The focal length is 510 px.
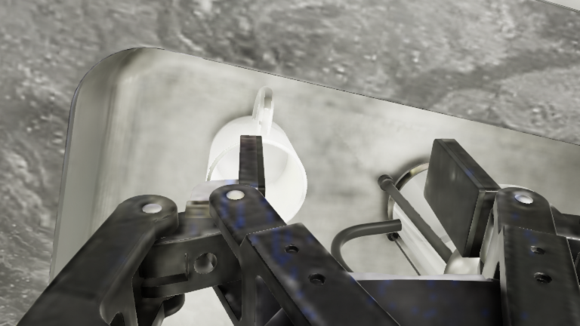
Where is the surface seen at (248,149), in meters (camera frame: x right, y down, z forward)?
(-0.012, -0.004, 0.144)

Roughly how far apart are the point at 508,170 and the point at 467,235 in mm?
435

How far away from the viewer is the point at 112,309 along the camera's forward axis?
3.30 inches

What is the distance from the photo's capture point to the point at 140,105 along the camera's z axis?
1.507ft

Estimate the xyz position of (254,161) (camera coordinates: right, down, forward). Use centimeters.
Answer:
(-0.9, -0.1, 13.6)

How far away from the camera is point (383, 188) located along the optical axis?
1.669 feet

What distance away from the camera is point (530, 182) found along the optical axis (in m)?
0.541

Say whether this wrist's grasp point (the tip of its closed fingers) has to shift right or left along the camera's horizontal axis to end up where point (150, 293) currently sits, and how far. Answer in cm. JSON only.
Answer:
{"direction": "left", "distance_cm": 4.7}

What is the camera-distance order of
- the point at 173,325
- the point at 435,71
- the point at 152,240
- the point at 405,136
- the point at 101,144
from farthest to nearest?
the point at 173,325
the point at 405,136
the point at 101,144
the point at 435,71
the point at 152,240

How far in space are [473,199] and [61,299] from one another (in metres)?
0.101

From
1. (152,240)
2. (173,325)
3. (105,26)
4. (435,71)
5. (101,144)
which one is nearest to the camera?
(152,240)

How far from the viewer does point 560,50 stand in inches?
13.56

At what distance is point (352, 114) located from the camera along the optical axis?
0.490 m

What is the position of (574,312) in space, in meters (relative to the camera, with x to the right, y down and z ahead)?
(0.046, 0.024, 0.082)

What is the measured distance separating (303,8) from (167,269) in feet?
0.785

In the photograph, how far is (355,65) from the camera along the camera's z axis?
0.329m

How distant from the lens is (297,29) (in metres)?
0.317

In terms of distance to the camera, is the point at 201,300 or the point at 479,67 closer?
the point at 479,67

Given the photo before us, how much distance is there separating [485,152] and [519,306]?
47.0cm

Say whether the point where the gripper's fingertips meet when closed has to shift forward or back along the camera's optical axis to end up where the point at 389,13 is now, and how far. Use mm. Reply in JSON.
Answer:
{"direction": "forward", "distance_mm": 154}

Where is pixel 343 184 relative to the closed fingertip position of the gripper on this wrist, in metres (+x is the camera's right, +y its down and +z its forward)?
(0.036, 0.022, 0.347)

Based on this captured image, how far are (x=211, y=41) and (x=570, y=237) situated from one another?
24.2 cm

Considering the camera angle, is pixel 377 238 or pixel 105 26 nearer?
pixel 105 26

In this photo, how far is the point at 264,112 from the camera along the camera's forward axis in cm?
40.1

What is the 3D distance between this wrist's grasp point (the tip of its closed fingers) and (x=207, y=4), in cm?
18.0

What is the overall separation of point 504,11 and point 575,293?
288 mm

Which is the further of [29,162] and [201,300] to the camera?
[201,300]
